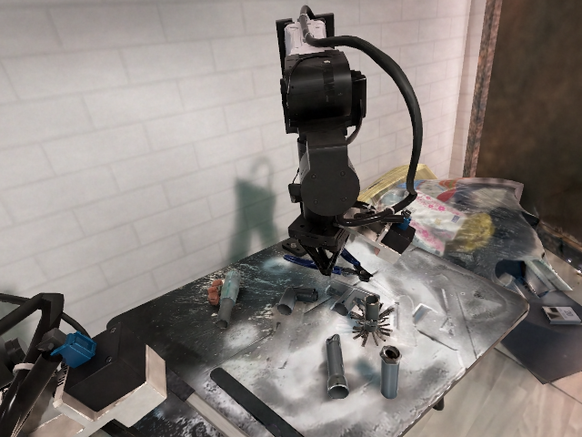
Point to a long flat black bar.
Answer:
(225, 378)

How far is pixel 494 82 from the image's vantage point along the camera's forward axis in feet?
4.071

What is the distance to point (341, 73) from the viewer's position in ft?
1.044

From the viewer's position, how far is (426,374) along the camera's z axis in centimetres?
43.9

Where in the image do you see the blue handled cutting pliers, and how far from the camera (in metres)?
(363, 277), 0.449 metres

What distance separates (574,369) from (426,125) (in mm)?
1010

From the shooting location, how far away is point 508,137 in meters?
1.215

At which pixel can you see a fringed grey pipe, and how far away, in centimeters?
(371, 315), 47.5 centimeters

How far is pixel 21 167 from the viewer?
648 mm

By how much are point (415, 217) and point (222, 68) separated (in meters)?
0.711

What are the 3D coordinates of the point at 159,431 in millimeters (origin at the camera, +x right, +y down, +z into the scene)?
(-170, 277, 410)

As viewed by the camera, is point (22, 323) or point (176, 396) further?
point (22, 323)

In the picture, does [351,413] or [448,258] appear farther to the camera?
[448,258]

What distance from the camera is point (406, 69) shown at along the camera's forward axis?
47.37 inches

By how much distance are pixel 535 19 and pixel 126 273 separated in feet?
4.803

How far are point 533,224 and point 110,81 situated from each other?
1.166 metres

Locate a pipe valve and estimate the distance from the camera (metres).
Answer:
(217, 288), 0.617 metres

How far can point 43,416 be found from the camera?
0.557 ft

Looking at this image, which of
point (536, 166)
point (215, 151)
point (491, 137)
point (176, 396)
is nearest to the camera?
point (176, 396)

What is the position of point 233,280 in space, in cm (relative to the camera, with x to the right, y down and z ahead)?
(-11.3, 12.2, 61.9)

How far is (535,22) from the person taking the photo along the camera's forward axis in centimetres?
101.9
